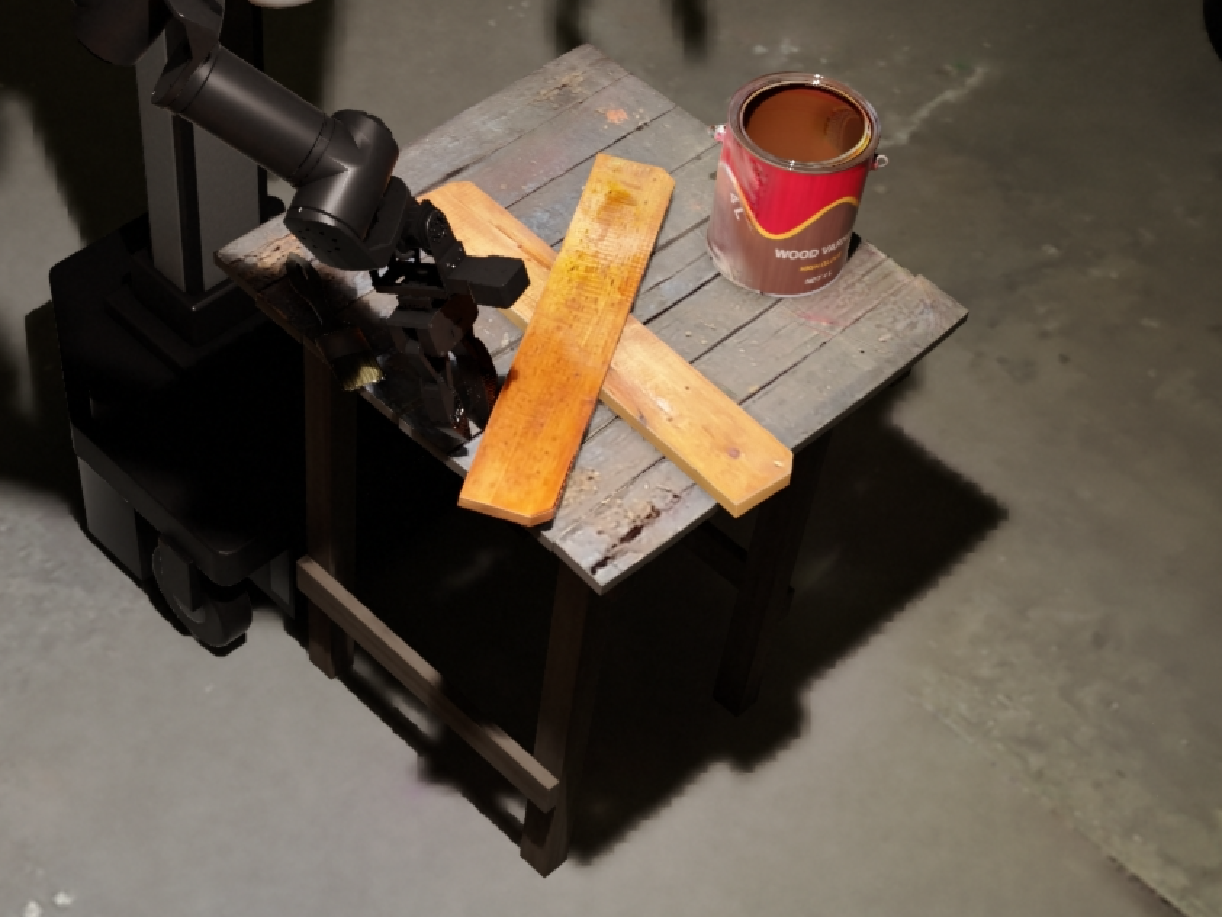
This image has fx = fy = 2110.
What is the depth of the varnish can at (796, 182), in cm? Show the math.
True size ≈ 25.6 cm
Edges: (795, 297), (798, 71)
Size in pixels = √((798 − 795)² + (297 − 71)²) = 226 px
Depth = focal length × true size ÷ size in pixels = 2110 × 25.6 ÷ 226 = 239.0 cm
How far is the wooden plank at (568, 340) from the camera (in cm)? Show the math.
True size ≈ 10.2 cm
Edges: (528, 325), (613, 357)
Size in pixels = √((613 − 528)² + (357 − 325)²) = 91 px
Depth = focal length × true size ÷ size in pixels = 2110 × 10.2 ÷ 91 = 236.5 cm
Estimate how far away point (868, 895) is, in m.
2.893
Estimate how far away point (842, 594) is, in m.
3.213
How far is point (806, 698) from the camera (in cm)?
309.0
